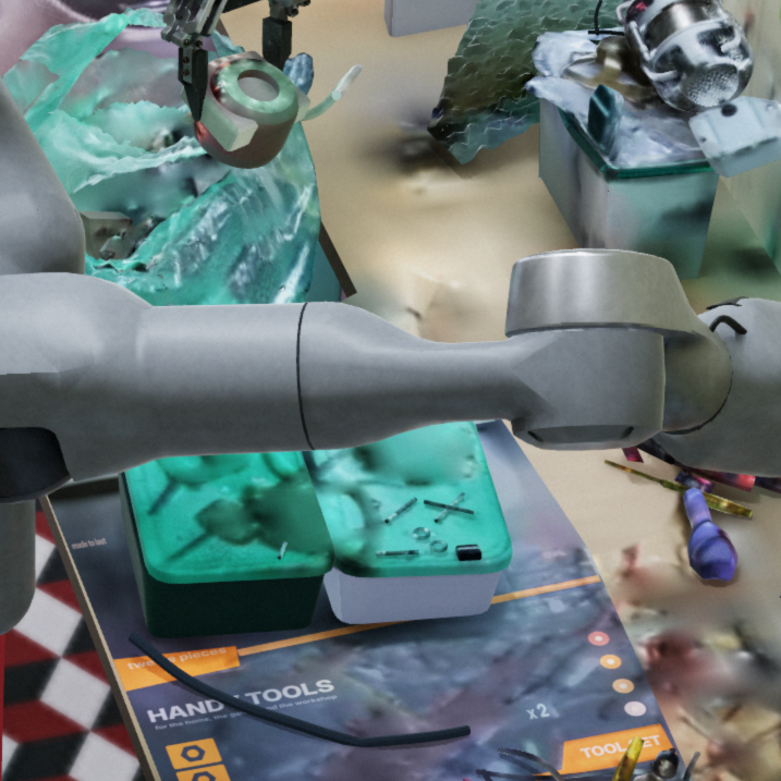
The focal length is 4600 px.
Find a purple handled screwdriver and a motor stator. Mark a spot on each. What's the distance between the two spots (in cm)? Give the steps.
Purple handled screwdriver: at (709, 544), depth ≈ 343.0 cm
Motor stator: at (242, 126), depth ≈ 345.7 cm
Gap in the image plane ≈ 46.7 cm
Depth gap = 345.7 − 343.0 = 2.7 cm
Distance = √(gap in the image plane² + depth gap²) = √(46.7² + 2.7²) = 46.8 cm
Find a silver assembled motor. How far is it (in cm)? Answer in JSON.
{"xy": [660, 2], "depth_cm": 365.8}
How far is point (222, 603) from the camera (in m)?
3.359
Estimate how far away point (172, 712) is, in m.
3.318
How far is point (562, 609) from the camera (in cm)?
340.9
